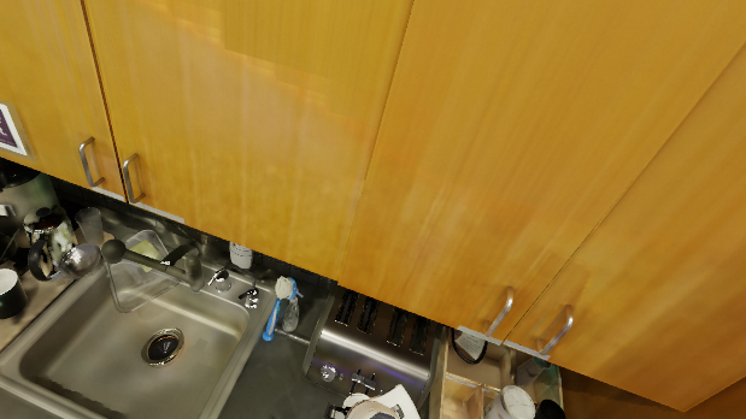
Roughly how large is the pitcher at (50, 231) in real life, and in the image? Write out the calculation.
True size ~ 19.9 cm
Edge pixels: (48, 204), (54, 273)
Apparent size = sqrt((54 - 48)**2 + (273 - 204)**2) = 69 px
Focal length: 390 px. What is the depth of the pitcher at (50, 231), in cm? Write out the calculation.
Distance = focal length * true size / apparent size = 390 * 19.9 / 69 = 112.5 cm
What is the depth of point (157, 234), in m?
1.33
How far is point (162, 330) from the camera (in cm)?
120.7
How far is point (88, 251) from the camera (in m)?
1.13
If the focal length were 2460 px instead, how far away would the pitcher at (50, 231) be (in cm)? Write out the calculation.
Distance = focal length * true size / apparent size = 2460 * 19.9 / 69 = 709.5 cm
